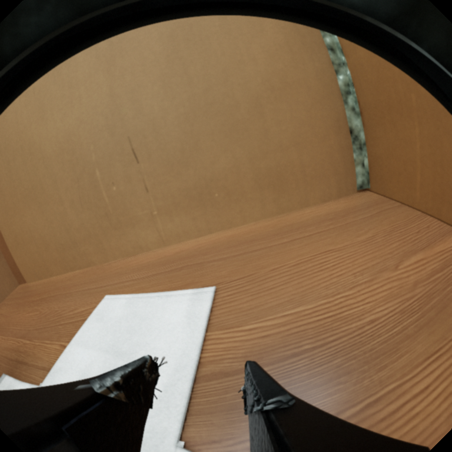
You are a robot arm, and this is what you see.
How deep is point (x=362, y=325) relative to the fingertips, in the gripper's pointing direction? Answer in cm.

12.7

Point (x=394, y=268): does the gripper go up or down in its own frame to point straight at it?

down

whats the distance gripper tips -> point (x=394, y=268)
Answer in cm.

35.0

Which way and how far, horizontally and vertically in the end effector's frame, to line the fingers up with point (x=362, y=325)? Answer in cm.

right 18.4 and down 7.1

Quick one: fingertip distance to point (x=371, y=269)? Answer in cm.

33.1

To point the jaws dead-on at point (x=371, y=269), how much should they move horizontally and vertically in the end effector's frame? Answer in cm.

right 25.5 and down 2.3

